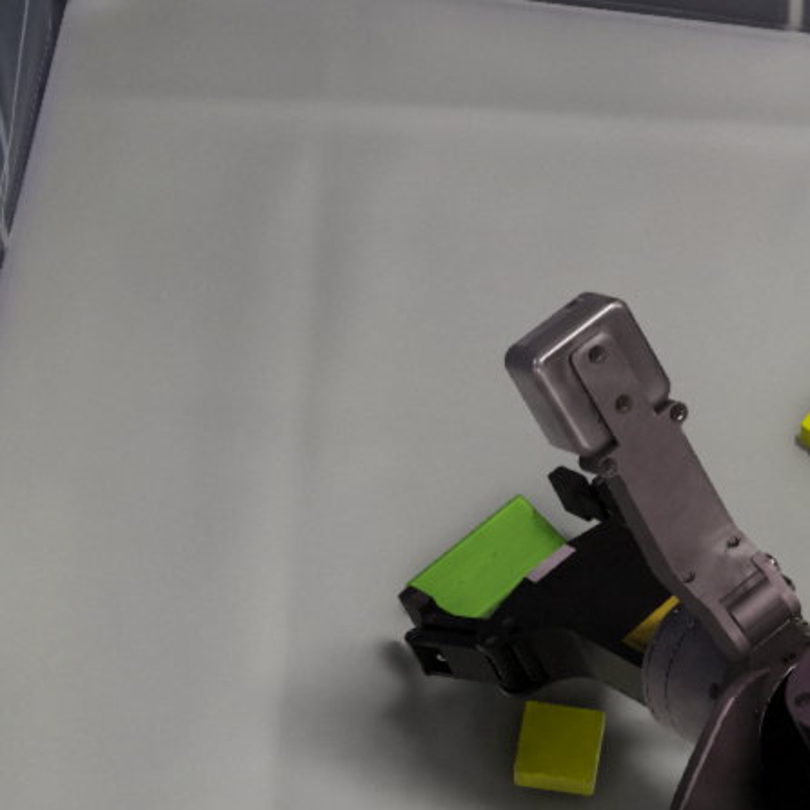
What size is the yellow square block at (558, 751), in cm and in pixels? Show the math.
Real size ≈ 3.2 cm
Edge pixels: (553, 789), (565, 706)
Size in pixels = √((565 − 553)² + (789 − 706)²) = 84 px
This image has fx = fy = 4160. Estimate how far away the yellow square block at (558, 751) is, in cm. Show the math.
Distance = focal length × real size ÷ size in pixels = 4160 × 3.2 ÷ 84 = 158.5 cm
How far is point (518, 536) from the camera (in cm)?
162.8
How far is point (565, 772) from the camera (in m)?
1.586
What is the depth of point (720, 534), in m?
1.417
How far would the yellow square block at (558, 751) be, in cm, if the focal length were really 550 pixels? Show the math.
Distance = focal length × real size ÷ size in pixels = 550 × 3.2 ÷ 84 = 21.0 cm
